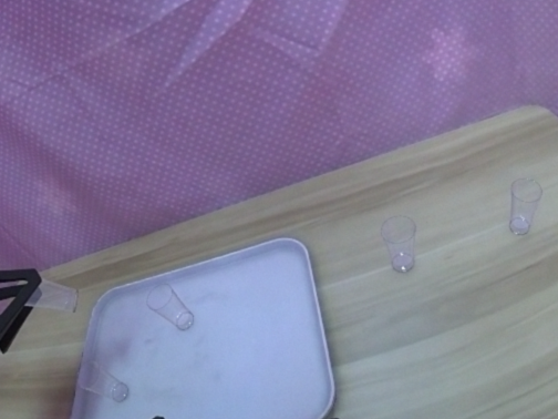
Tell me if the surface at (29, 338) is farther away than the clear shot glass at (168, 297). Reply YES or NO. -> YES
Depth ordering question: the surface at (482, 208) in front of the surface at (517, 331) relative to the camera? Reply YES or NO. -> NO
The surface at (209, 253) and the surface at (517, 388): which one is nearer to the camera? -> surface at (517, 388)
